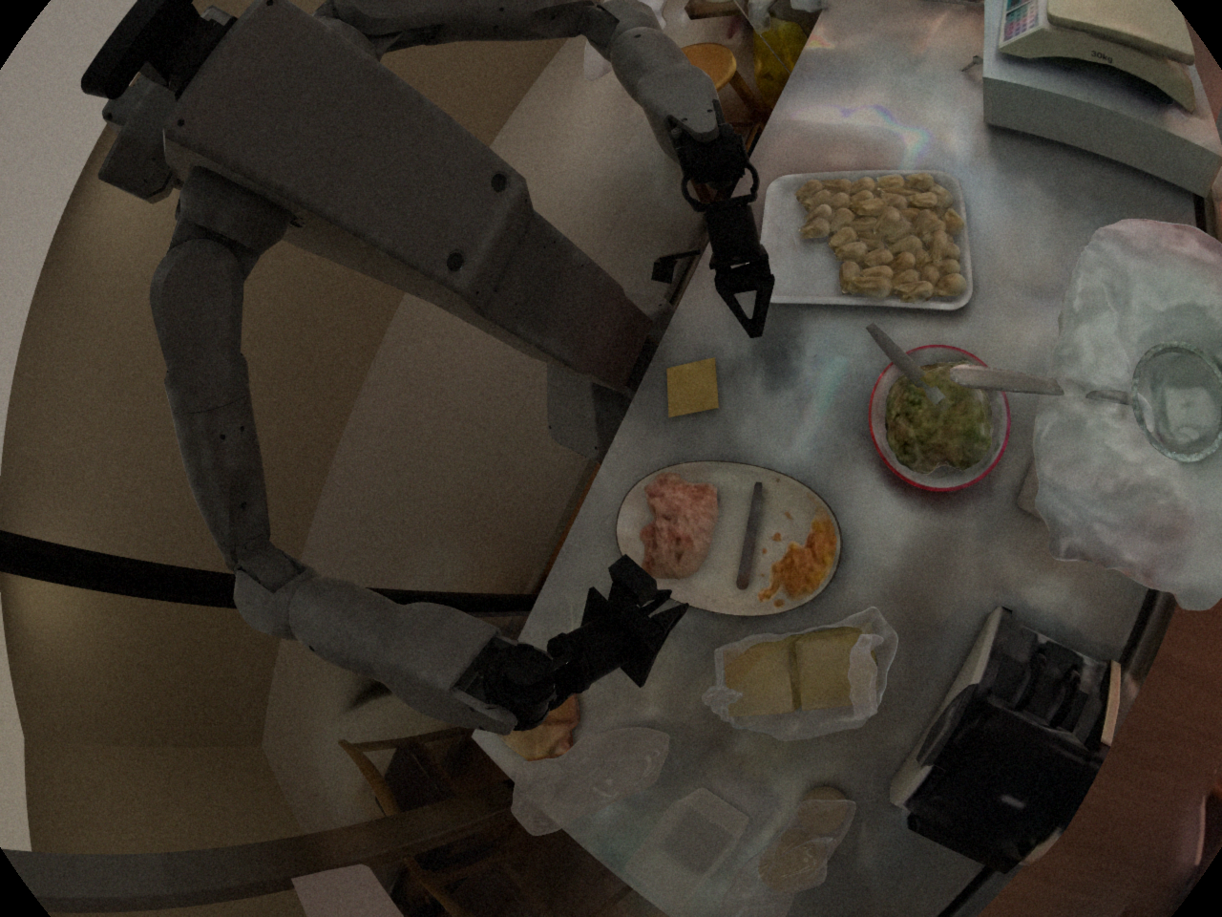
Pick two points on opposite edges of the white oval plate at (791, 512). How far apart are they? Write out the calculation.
Actual size: about 19.7 cm
Opposite edges: (713, 613), (743, 463)
Size in pixels = sqrt((743 - 713)^2 + (613 - 463)^2) = 153 px
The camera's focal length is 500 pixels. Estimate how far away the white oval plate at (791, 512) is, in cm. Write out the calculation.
Depth = focal length * actual size / size in pixels = 500 * 19.7 / 153 = 64.4 cm
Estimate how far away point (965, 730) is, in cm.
33.1
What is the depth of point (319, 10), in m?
0.36
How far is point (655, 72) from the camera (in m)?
0.50
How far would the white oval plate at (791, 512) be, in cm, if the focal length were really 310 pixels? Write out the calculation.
Depth = focal length * actual size / size in pixels = 310 * 19.7 / 153 = 39.9 cm
